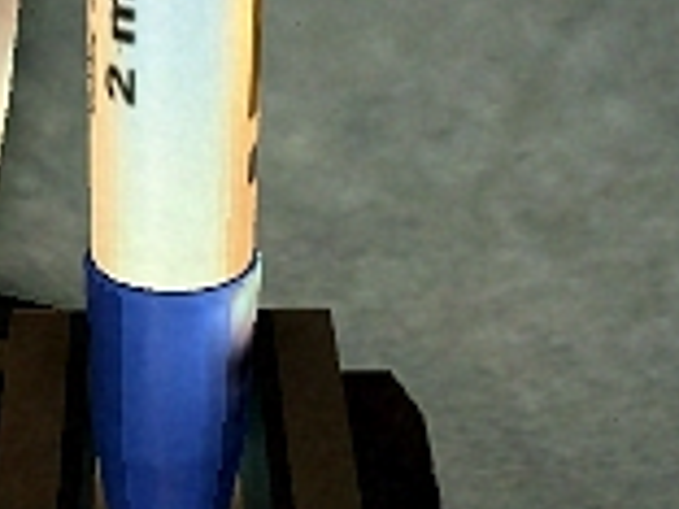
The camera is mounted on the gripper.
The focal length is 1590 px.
> The point at (x=420, y=311) further away than the point at (x=563, y=502)?
no
> Taking 20 centimetres as the threshold, is the point at (x=215, y=197) beyond it from the camera?
no
> For this image, determine the depth of the point at (x=189, y=472). Answer in cm. Number only.
13.1
> the depth at the point at (x=533, y=358)? Answer in cm. Number only.
41.9
